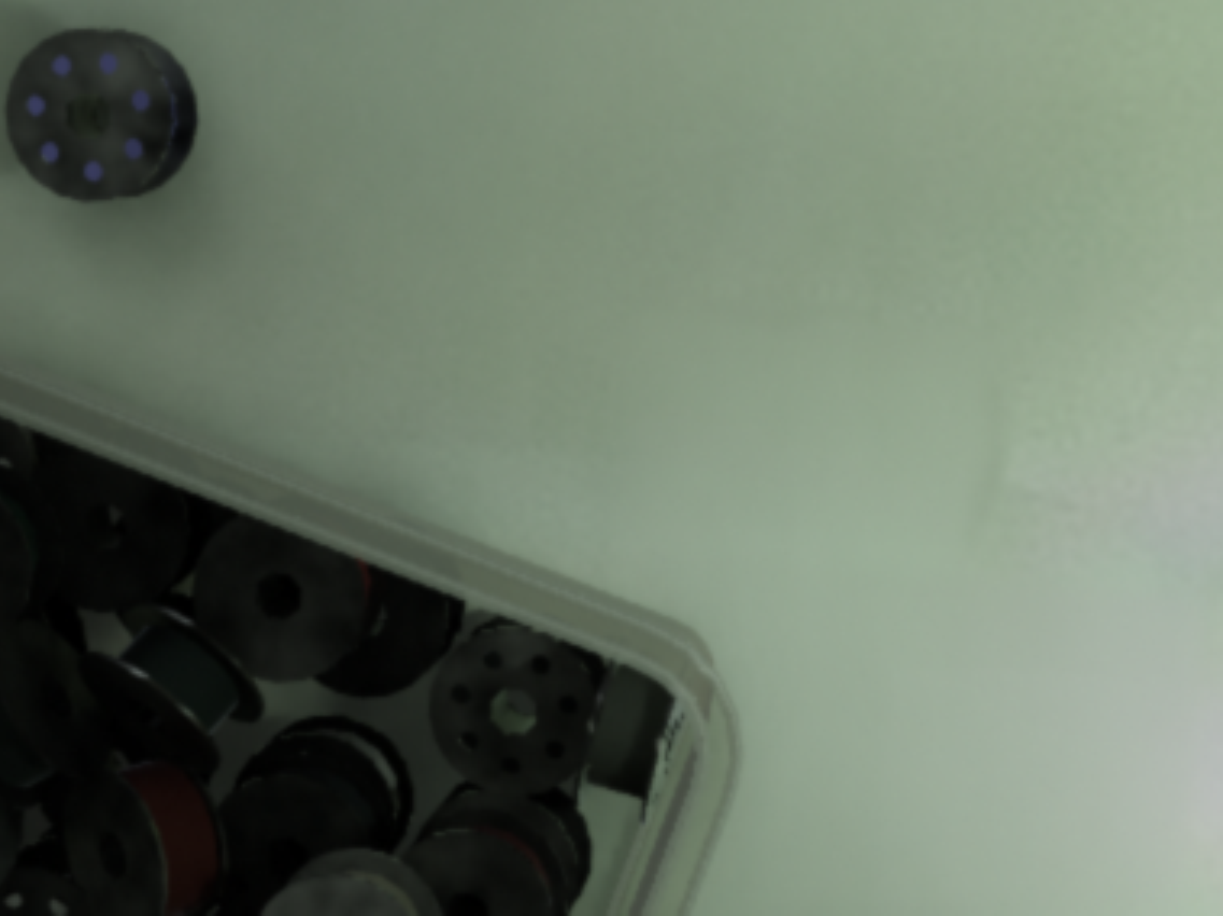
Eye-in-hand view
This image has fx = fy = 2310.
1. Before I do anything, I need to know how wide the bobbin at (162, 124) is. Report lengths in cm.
~2.2 centimeters
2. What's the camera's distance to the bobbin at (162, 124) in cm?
~27.8 centimeters
